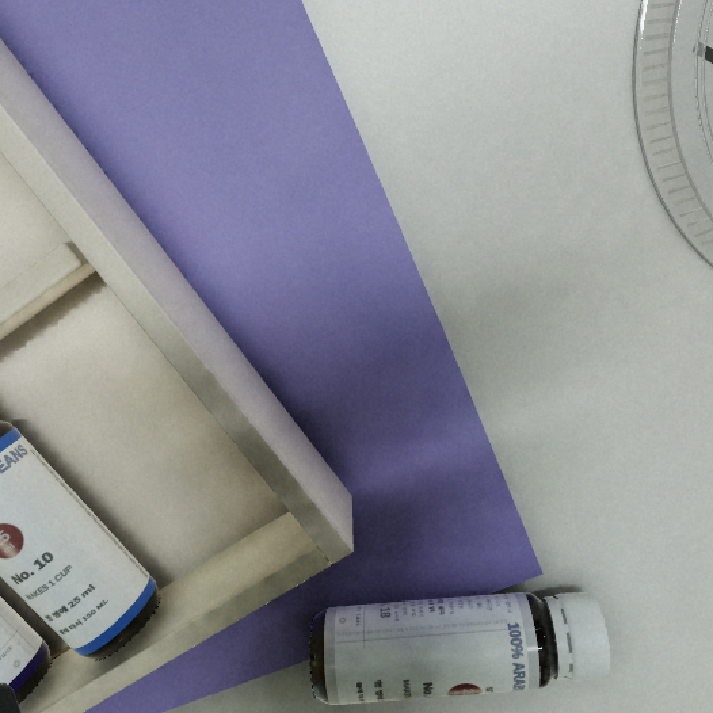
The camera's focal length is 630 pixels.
How far is the point at x=214, y=297 from me, looking through this camera?
(A) 7.3 cm
(B) 35.1 cm
(C) 16.0 cm
-> (C)
distance camera the point at x=316, y=441
(A) 17.1 cm
(B) 58.0 cm
(C) 31.5 cm
-> (A)
I need to know: is the point at x=100, y=208 over 6 cm from the camera?
(A) Yes
(B) No
-> (A)
Is the point at x=529, y=296 nearer the camera than the point at x=228, y=635, or is it the reverse?
(A) the point at x=228, y=635
(B) the point at x=529, y=296
-> (B)
Find the depth of the point at x=438, y=377.
(A) 16.4 cm
(B) 7.8 cm
(C) 11.3 cm
-> (A)
How far from the camera would you say the point at x=450, y=331 is?
(A) 35.3 cm
(B) 16.1 cm
-> (B)
Q: distance between the point at x=529, y=296 and the point at x=214, y=297?
(A) 3.6 cm
(B) 7.9 cm
(C) 1.7 cm
(D) 17.2 cm
-> (B)
